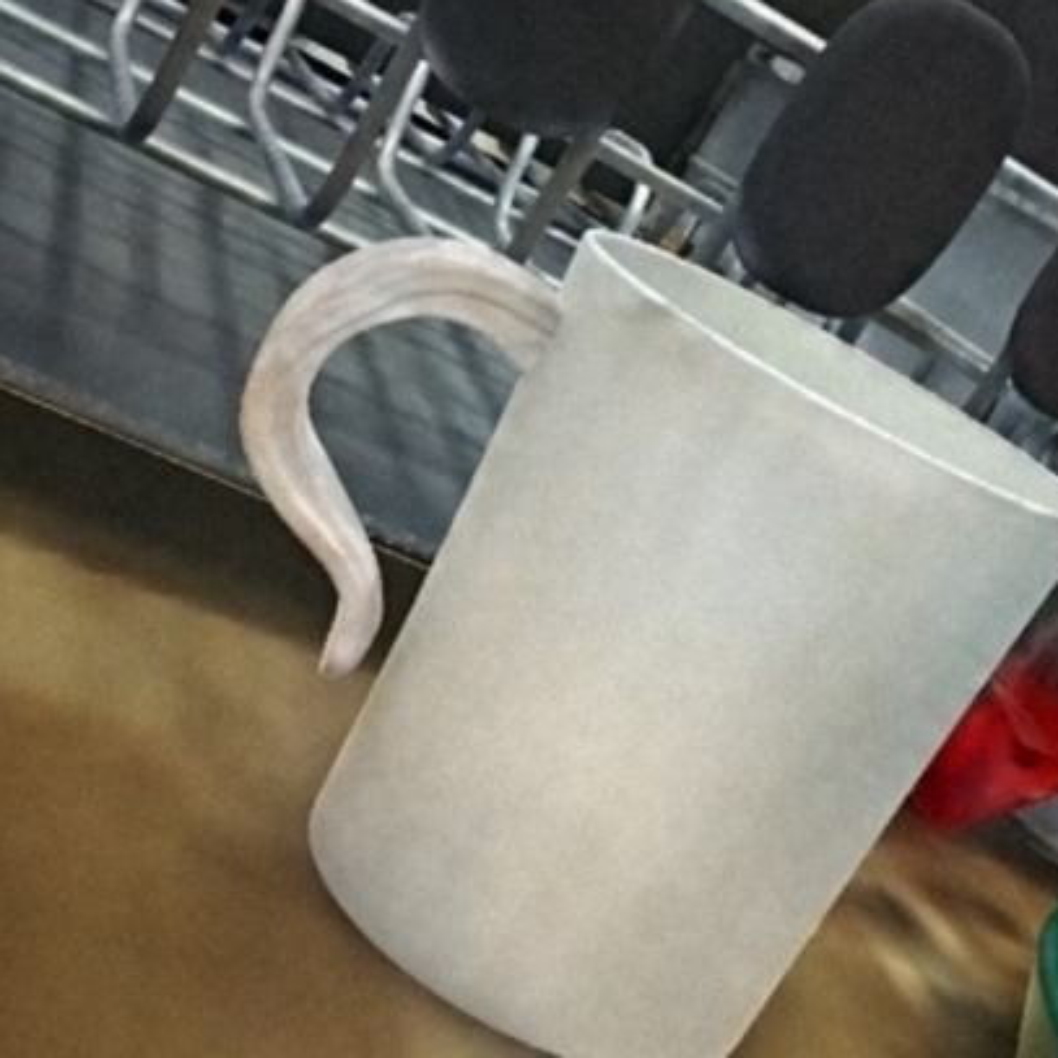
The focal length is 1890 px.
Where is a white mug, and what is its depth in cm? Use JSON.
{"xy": [622, 757], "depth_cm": 20.9}
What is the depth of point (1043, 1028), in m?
0.256
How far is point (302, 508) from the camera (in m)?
0.219
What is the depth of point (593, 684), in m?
0.208
